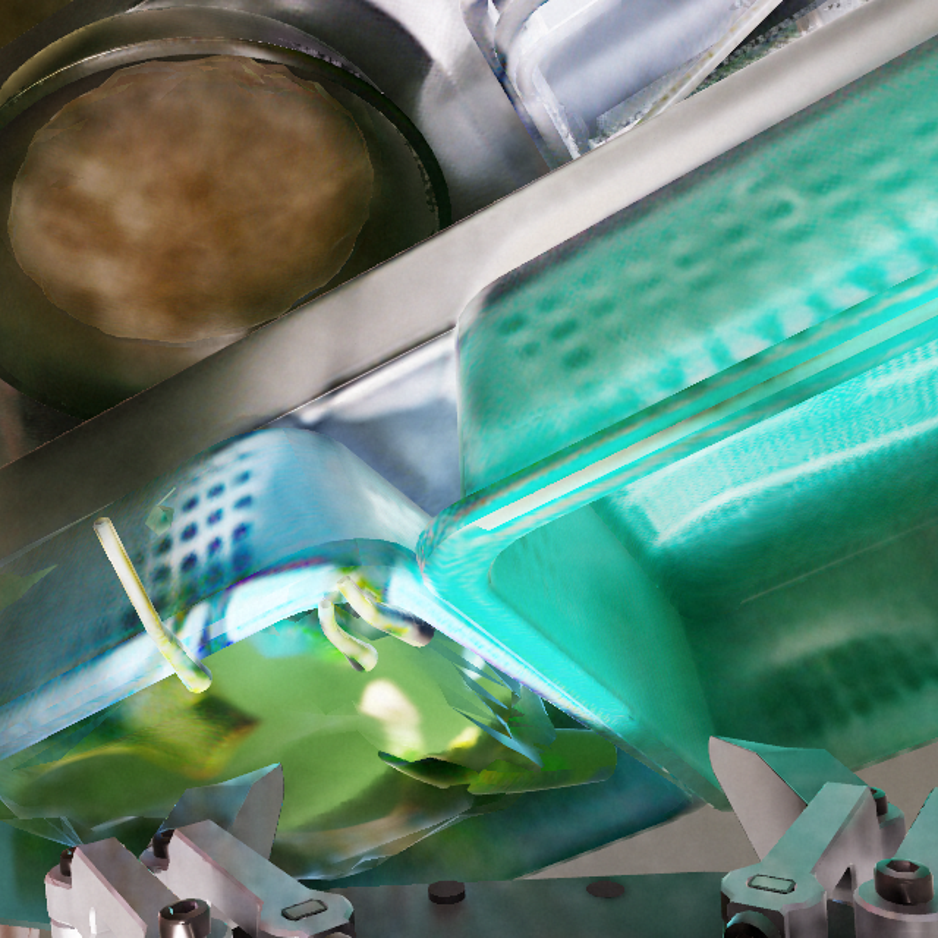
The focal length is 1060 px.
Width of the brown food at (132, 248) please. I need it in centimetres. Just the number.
20.6
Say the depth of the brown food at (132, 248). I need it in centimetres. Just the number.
61.4
